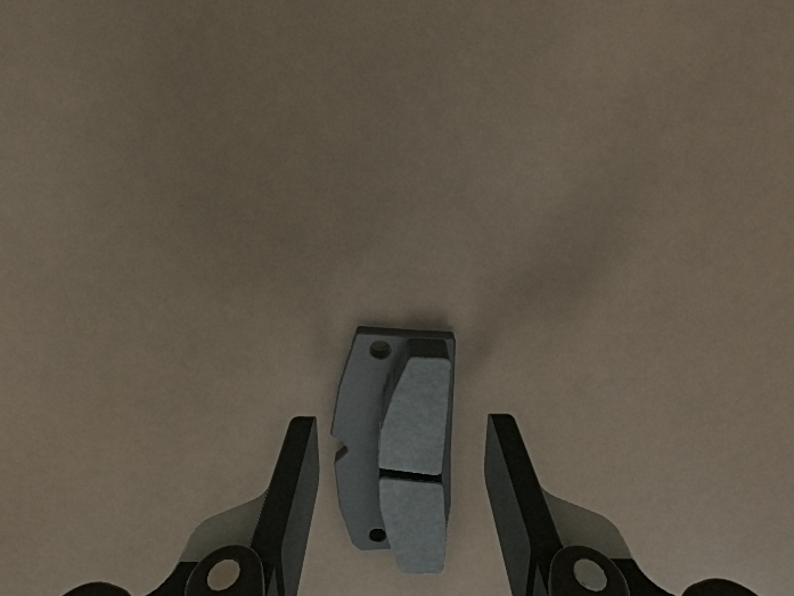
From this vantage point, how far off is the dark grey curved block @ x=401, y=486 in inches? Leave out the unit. 5.6
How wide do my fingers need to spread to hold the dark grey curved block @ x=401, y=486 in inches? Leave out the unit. 1.5
